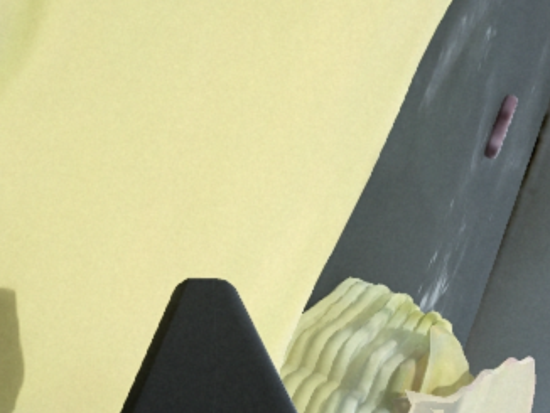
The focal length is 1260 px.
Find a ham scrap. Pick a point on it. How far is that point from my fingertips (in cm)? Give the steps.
Where the fingertips would meet: pixel (204, 327), depth: about 11.0 cm
Ham scrap: pixel (501, 123), depth: about 40.5 cm
Ahead = object depth - fingertip depth = 40.5 - 11.0 = 29.5 cm
Right of the fingertips: about 9.9 cm
Down from the fingertips: about -3.4 cm
Distance = sqrt(ahead^2 + right^2 + down^2) = sqrt(29.5^2 + 9.9^2 + (-3.4)^2) = 31.3 cm
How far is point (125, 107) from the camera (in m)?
0.130
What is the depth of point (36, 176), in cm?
11.9
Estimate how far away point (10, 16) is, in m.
0.106
